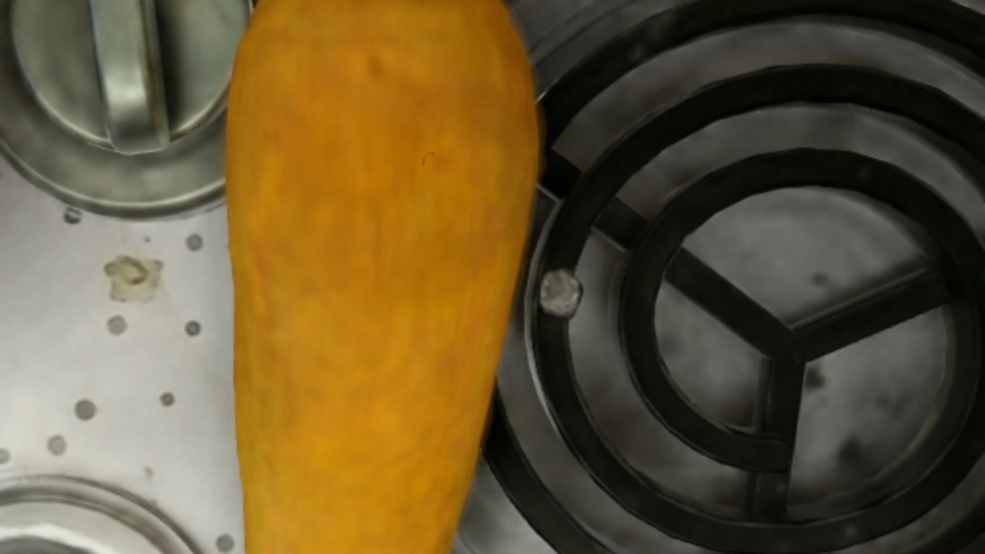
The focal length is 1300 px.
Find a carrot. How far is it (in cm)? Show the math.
Pixel: (396, 356)
Endpoints: (225, 380), (500, 380)
Size in pixels = 500 - 225 = 275 px
Physical size ≈ 3.5 cm
Depth = focal length * physical size / size in pixels = 1300 * 3.5 / 275 = 16.5 cm
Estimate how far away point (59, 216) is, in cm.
19.7
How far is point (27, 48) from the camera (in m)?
0.185
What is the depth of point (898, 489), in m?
0.182
